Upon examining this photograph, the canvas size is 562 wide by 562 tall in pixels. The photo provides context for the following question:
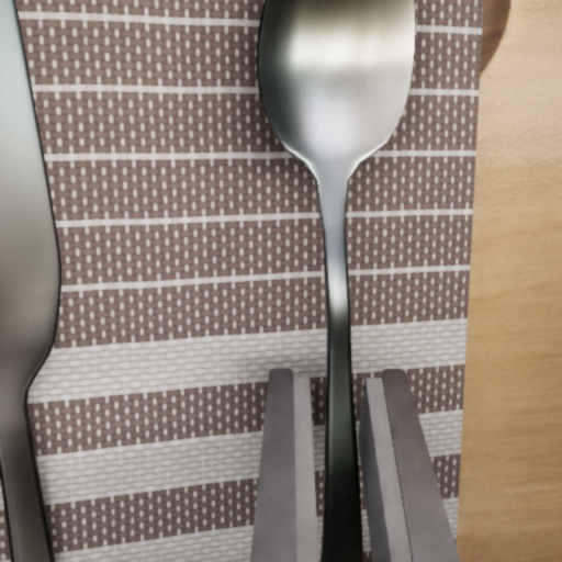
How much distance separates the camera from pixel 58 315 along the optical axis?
0.13 meters

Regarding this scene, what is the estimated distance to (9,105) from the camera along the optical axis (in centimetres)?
11.8

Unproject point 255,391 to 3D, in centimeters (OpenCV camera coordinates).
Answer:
(-0.6, 2.4, 14.1)

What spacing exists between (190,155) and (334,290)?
4.2 centimetres

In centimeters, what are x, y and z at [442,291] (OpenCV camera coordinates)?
(3.7, 0.2, 14.7)

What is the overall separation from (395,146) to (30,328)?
83 millimetres

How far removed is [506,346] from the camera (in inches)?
6.16

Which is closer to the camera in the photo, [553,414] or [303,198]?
[303,198]

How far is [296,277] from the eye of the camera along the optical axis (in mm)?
139

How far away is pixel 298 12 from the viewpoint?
0.11 metres

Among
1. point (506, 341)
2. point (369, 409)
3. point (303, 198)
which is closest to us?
point (369, 409)

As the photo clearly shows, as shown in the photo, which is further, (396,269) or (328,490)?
(396,269)

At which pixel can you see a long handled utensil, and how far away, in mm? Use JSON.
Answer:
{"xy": [347, 102], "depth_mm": 114}

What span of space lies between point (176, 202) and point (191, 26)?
3.4cm

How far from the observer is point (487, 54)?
14.5 centimetres

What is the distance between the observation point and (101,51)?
0.12m

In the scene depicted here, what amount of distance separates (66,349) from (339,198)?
6.3 cm

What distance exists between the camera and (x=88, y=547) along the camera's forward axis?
5.49 inches
